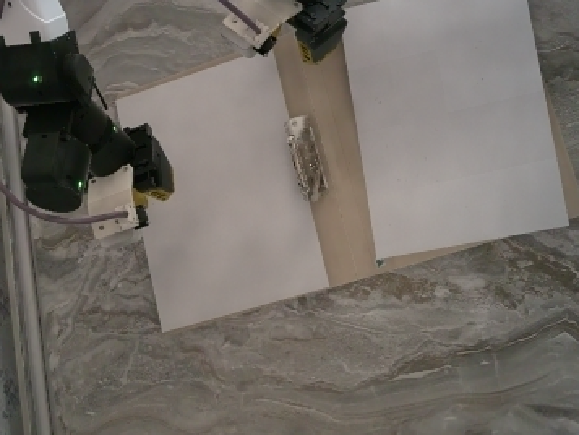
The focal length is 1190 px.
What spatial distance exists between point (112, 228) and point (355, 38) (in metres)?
0.371

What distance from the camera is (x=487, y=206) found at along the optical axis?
4.311 ft

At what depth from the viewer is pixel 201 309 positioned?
1.391m

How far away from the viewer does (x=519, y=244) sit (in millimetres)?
1300

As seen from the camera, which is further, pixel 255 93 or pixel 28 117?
pixel 255 93

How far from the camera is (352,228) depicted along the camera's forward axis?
1355mm

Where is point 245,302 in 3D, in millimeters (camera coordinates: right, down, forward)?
(-51, 98, 1377)

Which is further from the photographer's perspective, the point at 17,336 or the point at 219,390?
the point at 17,336

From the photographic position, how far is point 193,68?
1446 mm

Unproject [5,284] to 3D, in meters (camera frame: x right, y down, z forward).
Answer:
(-0.369, 0.088, 1.531)

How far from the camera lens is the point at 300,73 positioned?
4.606ft

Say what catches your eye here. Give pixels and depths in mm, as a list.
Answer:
- brown rectangular board (346, 241): 1355 mm
- white paper (419, 117): 1350 mm

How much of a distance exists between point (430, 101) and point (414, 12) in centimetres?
10.7

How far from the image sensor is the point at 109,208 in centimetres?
124.2

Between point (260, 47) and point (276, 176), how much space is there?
0.188 meters

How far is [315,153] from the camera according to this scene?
1.380 m

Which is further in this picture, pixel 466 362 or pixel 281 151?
pixel 281 151

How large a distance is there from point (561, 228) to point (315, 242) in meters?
0.271
